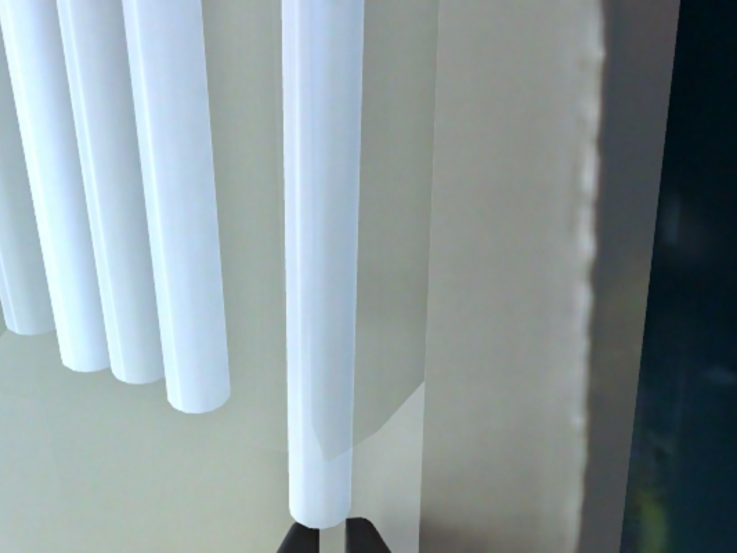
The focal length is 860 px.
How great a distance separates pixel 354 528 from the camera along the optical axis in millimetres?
106

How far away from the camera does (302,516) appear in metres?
0.10

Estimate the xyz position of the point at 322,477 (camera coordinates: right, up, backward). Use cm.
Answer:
(-0.5, -2.4, -10.1)

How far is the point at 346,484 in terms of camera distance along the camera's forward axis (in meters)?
0.10

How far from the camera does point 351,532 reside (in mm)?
104

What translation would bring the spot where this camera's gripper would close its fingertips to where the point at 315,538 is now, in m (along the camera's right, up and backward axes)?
(-0.001, 0.006, 0.011)

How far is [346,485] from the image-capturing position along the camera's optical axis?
10.4 centimetres

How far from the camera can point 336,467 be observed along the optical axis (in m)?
0.10

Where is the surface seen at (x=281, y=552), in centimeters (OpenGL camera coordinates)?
(-1.0, -3.2, -9.8)

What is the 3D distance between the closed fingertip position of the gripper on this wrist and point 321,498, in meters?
0.01

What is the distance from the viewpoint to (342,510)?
0.10 m

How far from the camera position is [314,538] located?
10.2 centimetres

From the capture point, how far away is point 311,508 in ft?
0.34

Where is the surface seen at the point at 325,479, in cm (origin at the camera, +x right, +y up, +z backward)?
(-0.5, -2.4, -10.1)
